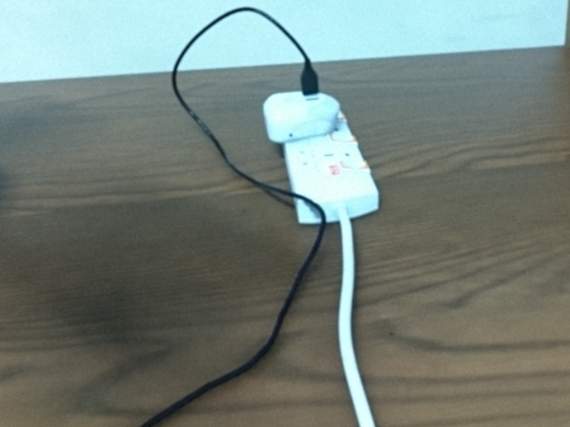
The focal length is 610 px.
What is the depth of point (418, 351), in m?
0.364
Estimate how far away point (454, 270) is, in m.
0.432
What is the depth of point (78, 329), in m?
0.383
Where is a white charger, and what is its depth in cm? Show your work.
Position in the image: (295, 112)
Edges: (264, 119), (338, 112)
Size in pixels = √((338 − 264)² + (119 − 112)²) = 74 px
True size ≈ 6.8 cm
Depth = focal length × true size ÷ size in pixels = 610 × 6.8 ÷ 74 = 56.1 cm
